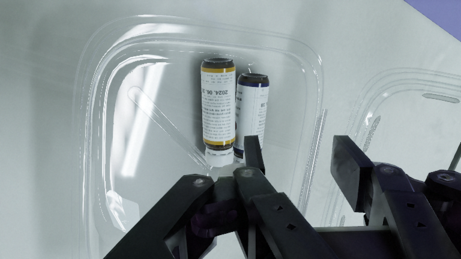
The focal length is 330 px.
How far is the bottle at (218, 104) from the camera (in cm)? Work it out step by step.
True size ≈ 6.6 cm
Edge pixels: (218, 57), (218, 149)
Size in pixels = 149 - 57 = 92 px
Distance = focal length * true size / size in pixels = 330 * 6.6 / 92 = 23.7 cm
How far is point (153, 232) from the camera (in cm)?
9.2
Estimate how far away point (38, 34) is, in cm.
18.6
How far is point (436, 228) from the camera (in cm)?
8.5
